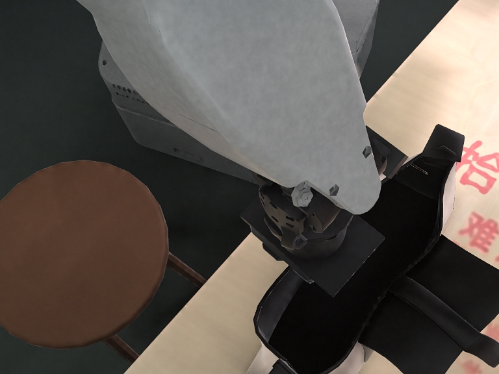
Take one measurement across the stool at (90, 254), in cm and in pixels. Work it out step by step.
Physical size ≈ 31.8 cm
Edges: (16, 337), (149, 190)
Size in the image = √((149 − 16)² + (337 − 190)²) = 198 px
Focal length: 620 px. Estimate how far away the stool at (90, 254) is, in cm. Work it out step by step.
Distance from the camera = focal length × physical size ÷ size in the image = 620 × 31.8 ÷ 198 = 99.6 cm
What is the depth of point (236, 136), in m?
0.298
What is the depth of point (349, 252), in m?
0.497
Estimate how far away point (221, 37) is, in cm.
27.7
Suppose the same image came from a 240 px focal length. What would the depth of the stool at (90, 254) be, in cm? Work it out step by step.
Distance from the camera = focal length × physical size ÷ size in the image = 240 × 31.8 ÷ 198 = 38.5 cm
